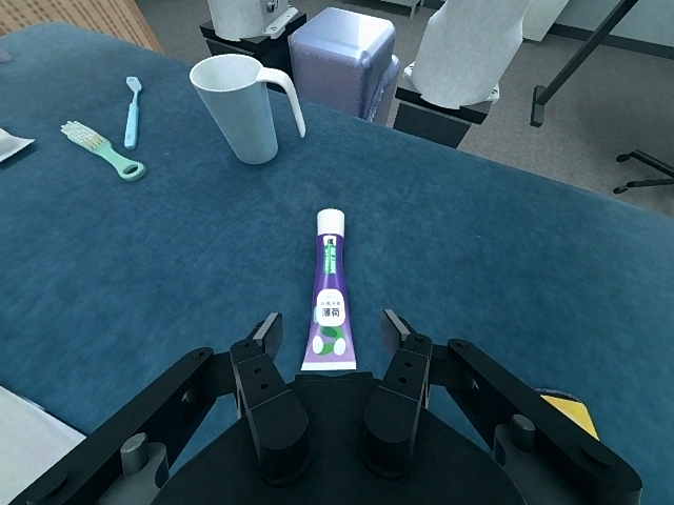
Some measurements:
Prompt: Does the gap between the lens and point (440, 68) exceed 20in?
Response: No

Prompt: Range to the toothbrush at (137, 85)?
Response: That's 14in.

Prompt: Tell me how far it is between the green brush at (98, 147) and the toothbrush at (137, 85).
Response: Roughly 6in.

